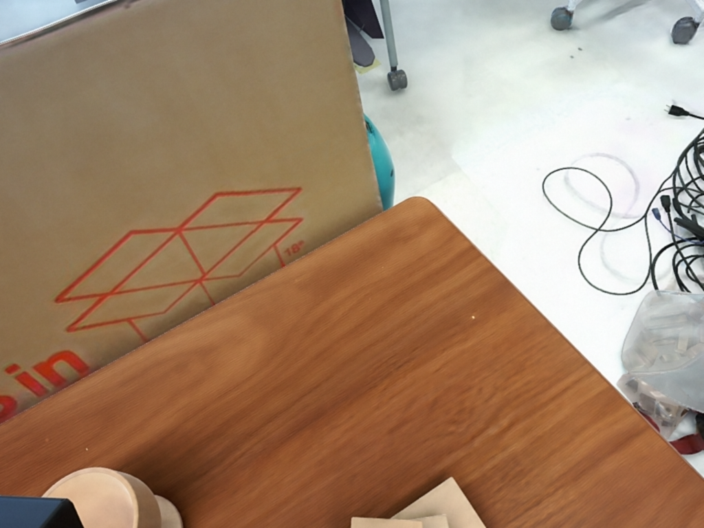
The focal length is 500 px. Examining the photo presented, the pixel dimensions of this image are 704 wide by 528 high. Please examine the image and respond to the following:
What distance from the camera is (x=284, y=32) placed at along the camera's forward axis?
253 millimetres

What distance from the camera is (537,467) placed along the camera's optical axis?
0.247 m

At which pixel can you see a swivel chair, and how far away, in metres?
(685, 26), 1.519 metres

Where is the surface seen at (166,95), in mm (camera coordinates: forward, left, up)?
(242, 90, 82)

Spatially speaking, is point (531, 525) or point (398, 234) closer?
point (531, 525)

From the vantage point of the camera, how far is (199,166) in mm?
271

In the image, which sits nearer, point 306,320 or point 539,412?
point 539,412

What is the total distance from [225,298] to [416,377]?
0.454 ft

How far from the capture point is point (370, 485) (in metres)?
0.248

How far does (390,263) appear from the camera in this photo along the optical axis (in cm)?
31.8

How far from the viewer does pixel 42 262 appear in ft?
0.847

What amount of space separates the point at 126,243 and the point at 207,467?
0.419 ft

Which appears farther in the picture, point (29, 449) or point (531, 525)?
point (29, 449)

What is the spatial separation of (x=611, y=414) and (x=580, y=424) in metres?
0.017

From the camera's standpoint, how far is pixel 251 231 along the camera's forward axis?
0.314m

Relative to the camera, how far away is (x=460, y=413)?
10.40 inches

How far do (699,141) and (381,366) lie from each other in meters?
1.444

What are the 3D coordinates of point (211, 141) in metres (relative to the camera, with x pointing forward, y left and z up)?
(0.267, 0.075, 0.065)
